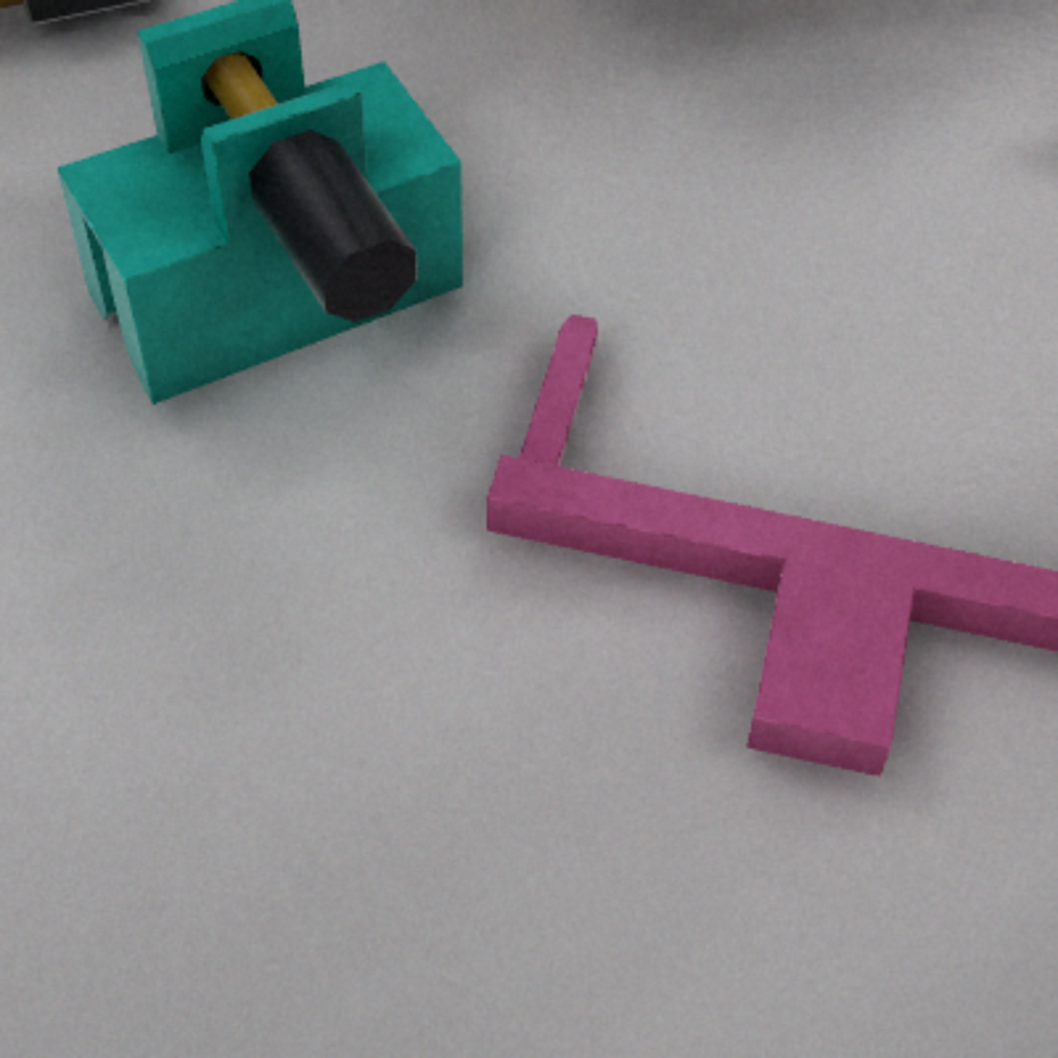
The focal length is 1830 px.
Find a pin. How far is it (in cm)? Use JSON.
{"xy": [353, 247], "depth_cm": 28.2}
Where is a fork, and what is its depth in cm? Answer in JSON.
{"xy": [821, 694], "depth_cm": 29.0}
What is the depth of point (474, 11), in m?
0.395
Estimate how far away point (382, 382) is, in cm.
33.3
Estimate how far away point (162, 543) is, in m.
0.308
